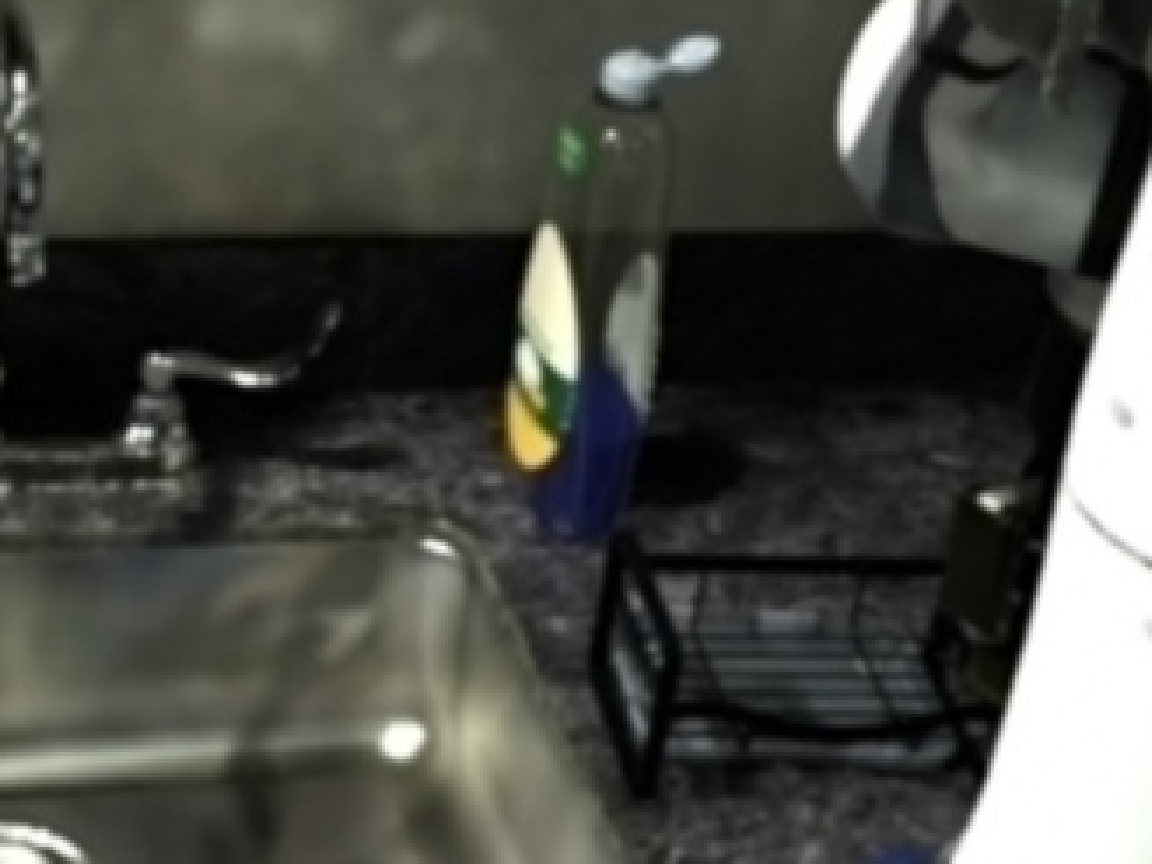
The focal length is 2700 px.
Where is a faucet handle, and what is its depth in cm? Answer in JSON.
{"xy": [169, 365], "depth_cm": 145.9}
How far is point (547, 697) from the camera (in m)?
1.34
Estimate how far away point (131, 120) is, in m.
1.50
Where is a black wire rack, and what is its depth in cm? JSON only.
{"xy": [807, 680], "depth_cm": 136.5}
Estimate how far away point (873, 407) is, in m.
1.63
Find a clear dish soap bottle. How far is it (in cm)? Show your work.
Pixel: (572, 281)
Edge pixels: (554, 531), (627, 97)
Apparent size = sqrt((627 - 554)^2 + (531 - 97)^2) = 440 px
Physical size ≈ 24.3 cm
Distance from the camera = focal length * physical size / apparent size = 2700 * 24.3 / 440 = 149.1 cm
